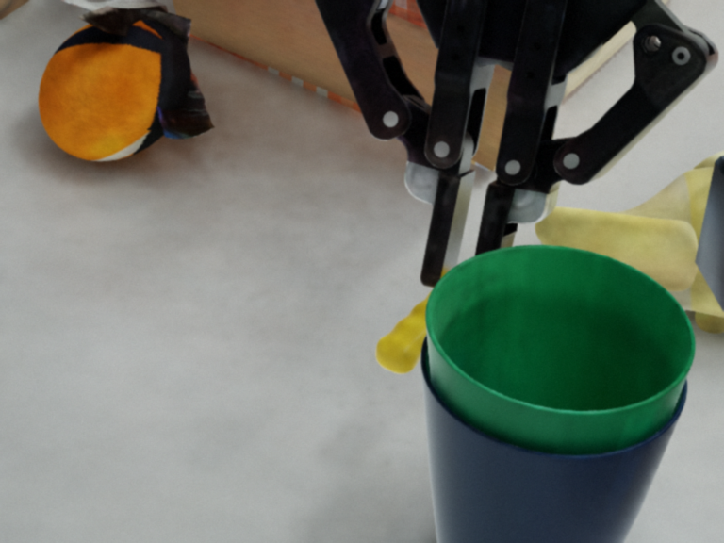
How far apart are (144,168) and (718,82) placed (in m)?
0.24

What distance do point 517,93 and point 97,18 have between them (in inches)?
7.26

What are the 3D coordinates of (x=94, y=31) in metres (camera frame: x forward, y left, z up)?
(1.029, 0.095, 0.086)

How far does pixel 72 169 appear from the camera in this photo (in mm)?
1046

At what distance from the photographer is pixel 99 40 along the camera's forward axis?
3.358 feet

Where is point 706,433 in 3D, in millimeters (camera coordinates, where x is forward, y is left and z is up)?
(961, -115, -54)

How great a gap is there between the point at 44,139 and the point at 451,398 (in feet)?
0.92

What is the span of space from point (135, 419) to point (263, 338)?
0.06 metres

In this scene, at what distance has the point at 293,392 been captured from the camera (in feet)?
3.14

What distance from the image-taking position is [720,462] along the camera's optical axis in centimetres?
95.0

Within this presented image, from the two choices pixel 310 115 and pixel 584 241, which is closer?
pixel 584 241

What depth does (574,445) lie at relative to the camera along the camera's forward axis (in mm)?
821

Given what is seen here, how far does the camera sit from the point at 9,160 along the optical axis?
41.19 inches

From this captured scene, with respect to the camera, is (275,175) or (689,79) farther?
(275,175)

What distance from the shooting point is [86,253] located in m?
1.01

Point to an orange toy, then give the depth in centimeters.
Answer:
(126, 69), 101.6 centimeters

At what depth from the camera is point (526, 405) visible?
2.663 feet

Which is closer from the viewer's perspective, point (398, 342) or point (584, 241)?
point (398, 342)
